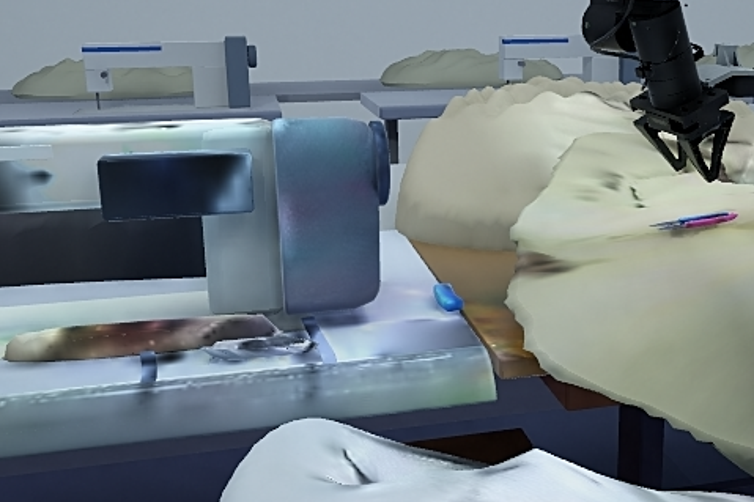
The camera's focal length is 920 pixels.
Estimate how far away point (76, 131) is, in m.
0.959
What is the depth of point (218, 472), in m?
2.207
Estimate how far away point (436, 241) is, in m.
1.348
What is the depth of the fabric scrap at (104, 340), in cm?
88.9
